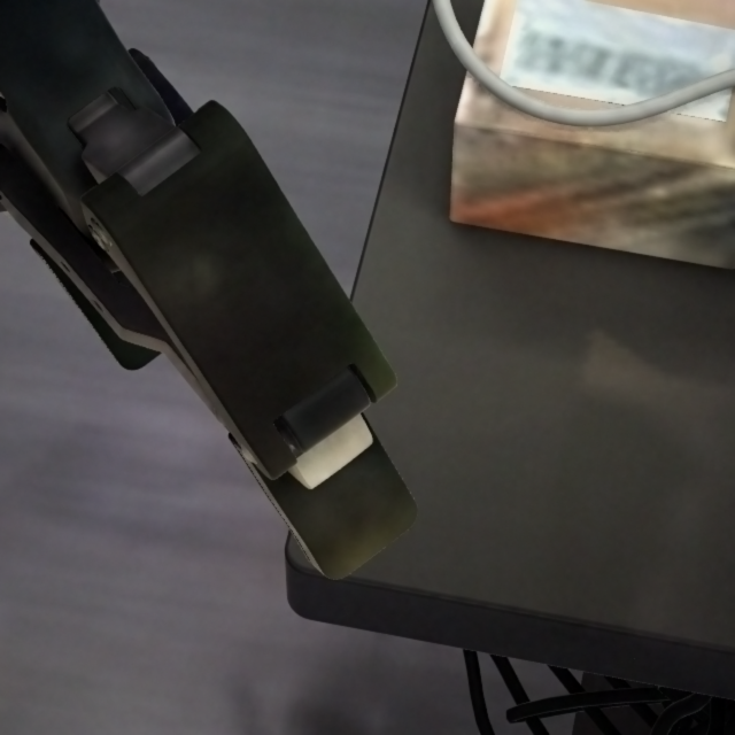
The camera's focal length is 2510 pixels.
Q: how far away is the small box at pixel (680, 161) from the camera in this shot
[A] 750 millimeters [B] 511 millimeters [C] 1099 millimeters [D] 349 millimeters
A: A
Q: Which of these two is further from the camera: the light grey cable at pixel (458, 38), the spot at (15, 246)?
[A] the spot at (15, 246) [B] the light grey cable at pixel (458, 38)
A: A
Q: Checking: how far is the small box at pixel (680, 161) from the light grey cable at pixel (458, 38)?
[A] 79 millimeters [B] 45 millimeters [C] 26 millimeters [D] 15 millimeters
A: A
Q: Looking at this photo, what's the depth of the spot at (219, 393)?
[A] 396 millimeters [B] 931 millimeters [C] 607 millimeters [D] 259 millimeters
A: A
Q: Checking: how far is the spot at (129, 139) from the spot at (226, 386)?
[A] 42 millimeters [B] 24 millimeters [C] 13 millimeters [D] 74 millimeters
A: A
